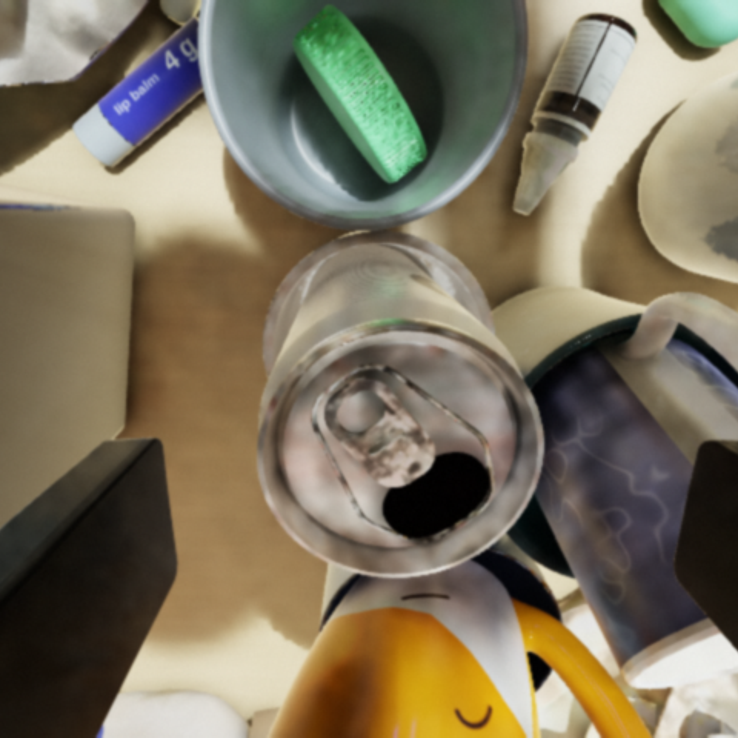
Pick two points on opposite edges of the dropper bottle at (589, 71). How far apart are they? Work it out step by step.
Actual size: about 2.5 cm
Edges: (558, 57), (616, 83)
Apparent size = sqrt((616 - 558)^2 + (83 - 57)^2) = 64 px
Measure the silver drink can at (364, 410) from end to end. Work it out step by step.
Actual size: about 5.9 cm
Edges: (286, 339), (502, 535)
Apparent size = sqrt((502 - 286)^2 + (535 - 339)^2) = 292 px
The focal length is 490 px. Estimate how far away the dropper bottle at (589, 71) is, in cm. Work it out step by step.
Depth = focal length * actual size / apparent size = 490 * 2.5 / 64 = 19.1 cm
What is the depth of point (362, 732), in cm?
12.7
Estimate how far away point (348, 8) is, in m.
0.19
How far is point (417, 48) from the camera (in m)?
0.20
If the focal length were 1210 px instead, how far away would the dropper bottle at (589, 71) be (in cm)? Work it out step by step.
Depth = focal length * actual size / apparent size = 1210 * 2.5 / 64 = 47.3 cm
